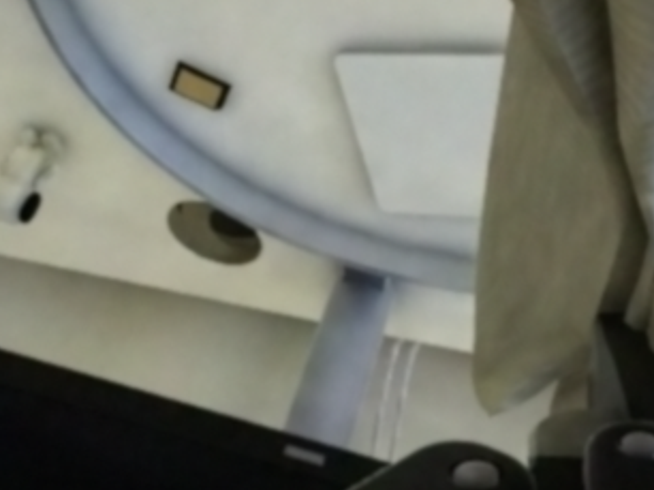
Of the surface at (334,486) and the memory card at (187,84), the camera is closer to the surface at (334,486).
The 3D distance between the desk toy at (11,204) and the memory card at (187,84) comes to 13.1 cm.
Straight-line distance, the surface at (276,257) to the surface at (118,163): 11.7 cm.
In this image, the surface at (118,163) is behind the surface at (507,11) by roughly 18.4 cm.
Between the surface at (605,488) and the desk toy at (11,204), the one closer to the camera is the surface at (605,488).
